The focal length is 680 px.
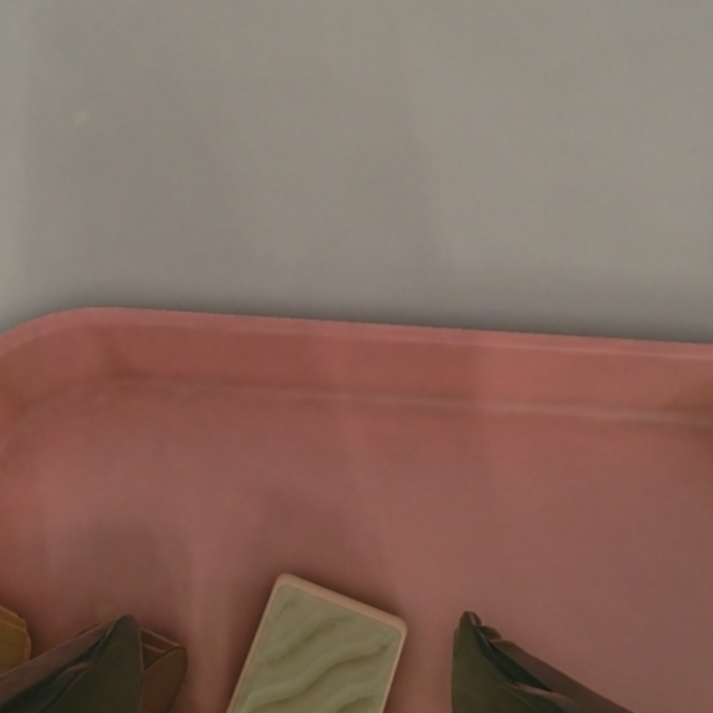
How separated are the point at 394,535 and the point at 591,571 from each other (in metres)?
0.04

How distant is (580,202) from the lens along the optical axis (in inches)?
6.49

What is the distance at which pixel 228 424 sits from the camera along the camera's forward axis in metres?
0.14

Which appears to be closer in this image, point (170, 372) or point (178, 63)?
point (170, 372)

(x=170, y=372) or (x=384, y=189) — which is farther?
(x=384, y=189)

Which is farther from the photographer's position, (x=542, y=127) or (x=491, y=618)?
(x=542, y=127)

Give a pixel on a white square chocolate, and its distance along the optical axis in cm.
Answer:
(295, 690), 10.9 cm

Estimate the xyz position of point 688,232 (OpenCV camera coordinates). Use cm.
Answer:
(7.8, -2.9, 16.3)

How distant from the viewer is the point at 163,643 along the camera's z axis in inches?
4.38

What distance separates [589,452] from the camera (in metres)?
0.14

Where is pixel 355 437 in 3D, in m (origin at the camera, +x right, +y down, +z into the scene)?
(0.000, 0.016, 0.139)

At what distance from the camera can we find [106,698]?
3.05 inches

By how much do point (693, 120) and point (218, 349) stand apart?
13.3 centimetres

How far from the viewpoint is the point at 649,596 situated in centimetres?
13.0

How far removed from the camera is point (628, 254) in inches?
6.31

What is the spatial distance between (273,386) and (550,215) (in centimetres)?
7.8

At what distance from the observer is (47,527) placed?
13.0 cm

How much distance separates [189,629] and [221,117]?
0.396 feet
